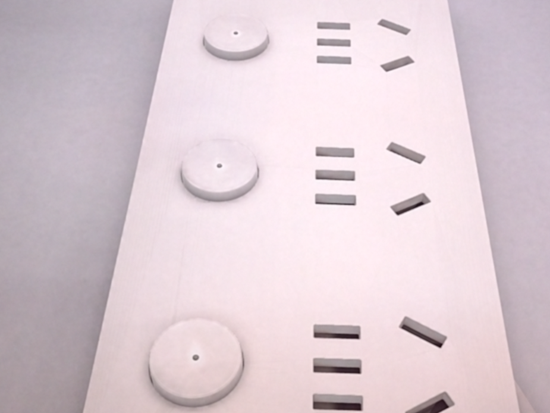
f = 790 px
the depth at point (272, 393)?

about 123 millimetres

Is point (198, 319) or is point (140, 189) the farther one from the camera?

point (140, 189)

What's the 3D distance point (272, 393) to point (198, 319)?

about 17 millimetres

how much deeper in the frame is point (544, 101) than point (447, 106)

about 49 millimetres

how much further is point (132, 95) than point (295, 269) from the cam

about 77 millimetres

